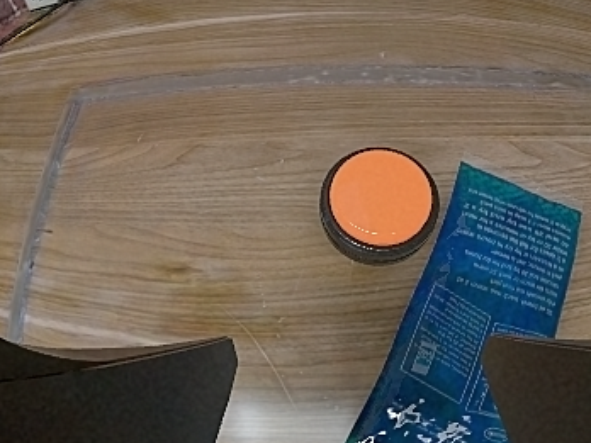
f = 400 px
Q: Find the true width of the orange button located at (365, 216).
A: 86 millimetres
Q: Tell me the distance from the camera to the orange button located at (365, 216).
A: 268 millimetres
